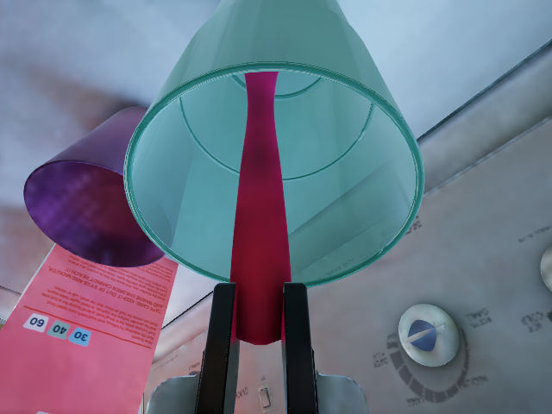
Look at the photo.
(1) Need the farther of the surface at 29,17 and the red utensil near 262,298 from the camera.
(A) the red utensil near 262,298 (B) the surface at 29,17
Solution: B
(2) Which is at less depth: the surface at 523,242 or the surface at 424,243?
(A) the surface at 424,243 (B) the surface at 523,242
Solution: B
(3) closer one? the surface at 80,233 / the surface at 385,310
(A) the surface at 385,310 (B) the surface at 80,233
Solution: B
(4) What's the camera's distance to the washer knob near 436,348?
(A) 16 inches (B) 9 inches
Solution: B
(5) distance camera the surface at 14,93
(A) 9 inches (B) 4 inches
Solution: A
(6) Work out how far the surface at 90,193 is from the camera's viewpoint.
(A) 13 inches (B) 9 inches (C) 18 inches (D) 27 inches
Solution: B
